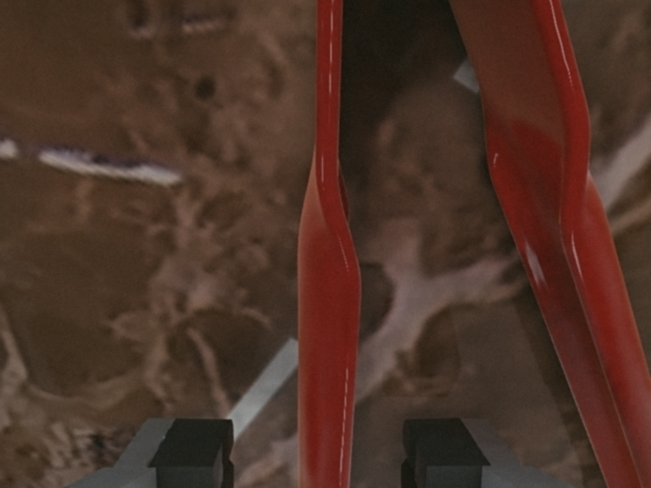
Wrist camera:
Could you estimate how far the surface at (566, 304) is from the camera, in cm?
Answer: 7.4 centimeters
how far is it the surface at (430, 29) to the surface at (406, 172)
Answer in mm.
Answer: 20 millimeters
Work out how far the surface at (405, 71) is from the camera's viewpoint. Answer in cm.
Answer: 6.4 centimeters
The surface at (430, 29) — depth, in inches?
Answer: 2.4 inches
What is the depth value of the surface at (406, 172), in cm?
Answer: 7.0 centimeters
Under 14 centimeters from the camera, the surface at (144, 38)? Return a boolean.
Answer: true
